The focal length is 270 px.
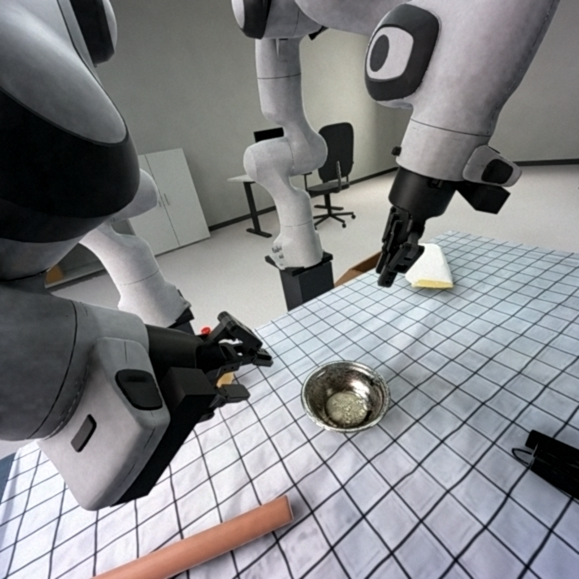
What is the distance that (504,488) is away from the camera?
0.31m

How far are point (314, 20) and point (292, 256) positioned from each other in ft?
1.87

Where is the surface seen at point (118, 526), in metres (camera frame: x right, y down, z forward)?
(-0.218, 0.301, 0.347)

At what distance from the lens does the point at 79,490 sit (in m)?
0.15

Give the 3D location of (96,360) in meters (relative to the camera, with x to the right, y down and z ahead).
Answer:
(-0.113, 0.042, 0.160)

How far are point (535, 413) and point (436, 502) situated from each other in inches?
7.86

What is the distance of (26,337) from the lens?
0.14 m

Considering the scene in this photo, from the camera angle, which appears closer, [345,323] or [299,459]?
[299,459]

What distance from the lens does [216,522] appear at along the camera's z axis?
1.091ft

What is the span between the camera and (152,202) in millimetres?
667

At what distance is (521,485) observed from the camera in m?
0.31

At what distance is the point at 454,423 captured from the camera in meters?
0.39

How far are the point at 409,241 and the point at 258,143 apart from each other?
58.9cm

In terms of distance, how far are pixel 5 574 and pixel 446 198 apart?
69.1 centimetres

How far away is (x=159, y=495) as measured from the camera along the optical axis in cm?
37.2

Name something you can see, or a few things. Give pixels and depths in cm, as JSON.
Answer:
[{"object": "wooden stick", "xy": [213, 545], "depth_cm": 29.4}, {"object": "steel bowl", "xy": [349, 396], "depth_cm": 45.5}, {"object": "black stapler", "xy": [557, 471], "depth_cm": 29.5}]

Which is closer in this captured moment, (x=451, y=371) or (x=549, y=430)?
(x=549, y=430)

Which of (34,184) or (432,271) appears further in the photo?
(432,271)
